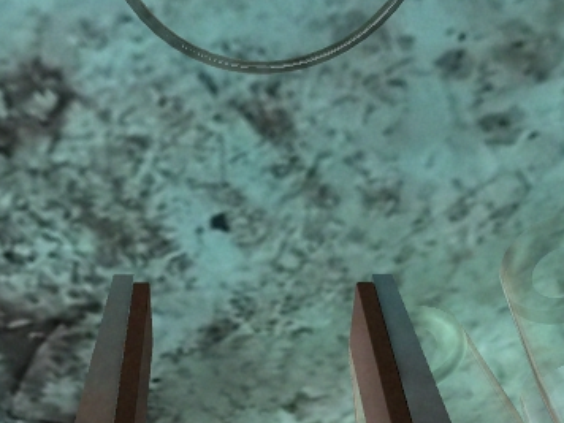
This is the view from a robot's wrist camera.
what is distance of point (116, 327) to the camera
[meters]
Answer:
roughly 0.136 m
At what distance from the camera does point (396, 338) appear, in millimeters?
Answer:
roughly 137 mm
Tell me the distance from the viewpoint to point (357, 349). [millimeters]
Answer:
roughly 150 mm
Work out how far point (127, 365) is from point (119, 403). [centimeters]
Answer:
roughly 0.8 cm
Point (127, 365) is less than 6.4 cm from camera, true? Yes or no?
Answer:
no
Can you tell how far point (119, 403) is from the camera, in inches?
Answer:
roughly 4.8 in
